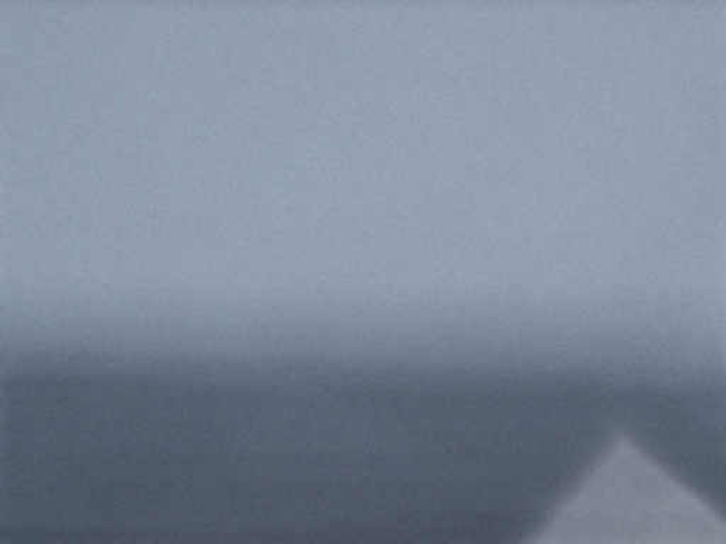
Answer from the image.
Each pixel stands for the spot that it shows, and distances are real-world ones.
What distance is there between point (342, 452) and point (194, 216)?
13 millimetres
What distance is there between point (685, 189) and point (516, 247)?
6 millimetres
What distance is there between point (515, 299) and point (529, 495)?
11 millimetres
What depth does the camera see point (515, 299) at?
[A] 24 millimetres
[B] 51 millimetres
[C] 12 millimetres
[D] 6 millimetres
A
